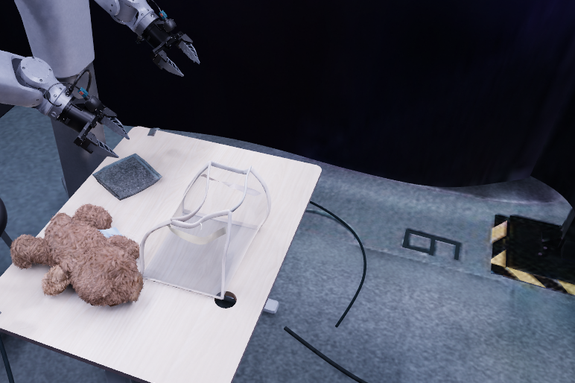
**Question:** i wonder if the clear bag is wider than 8.7 centimetres
**Answer:** yes

**Question:** Report the depth value at the brown teddy bear. No need to be exact. Write numbers in words.
**Answer:** one hundred twenty-one centimetres

**Question:** Find the real distance, not the image one, between the brown teddy bear at (97, 281) and the clear bag at (208, 238). No need to be exact. Write numbers in words.
**Answer:** twenty-five centimetres

**Question:** Okay, and how long is the clear bag? No need to be exact. Write numbers in words.
**Answer:** thirty-two centimetres

**Question:** Would you say the grey folded cloth or the clear bag is farther from the camera?
**Answer:** the grey folded cloth

